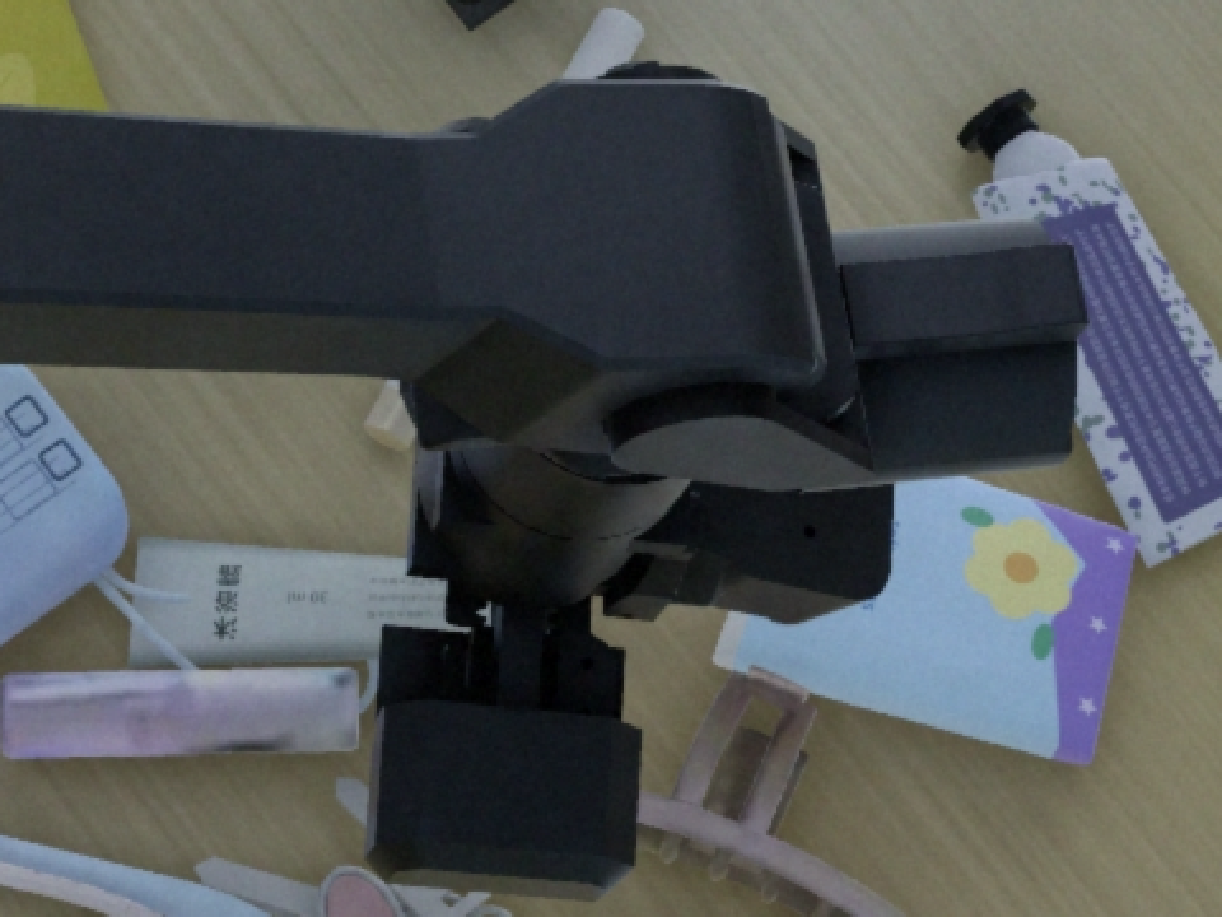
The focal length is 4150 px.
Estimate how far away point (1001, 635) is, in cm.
108.2
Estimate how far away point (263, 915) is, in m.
1.074
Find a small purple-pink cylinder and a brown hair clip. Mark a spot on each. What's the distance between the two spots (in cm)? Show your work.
Small purple-pink cylinder: pixel (131, 709), depth: about 107.2 cm
Brown hair clip: pixel (686, 829), depth: about 105.9 cm
Gap across the image: about 14.7 cm
Depth gap = 107.2 - 105.9 = 1.3 cm
Total distance = sqrt(gap across the image^2 + depth gap^2) = sqrt(14.7^2 + 1.3^2) = 14.8 cm
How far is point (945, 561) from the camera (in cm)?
108.6
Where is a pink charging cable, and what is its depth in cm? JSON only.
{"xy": [72, 892], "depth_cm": 106.2}
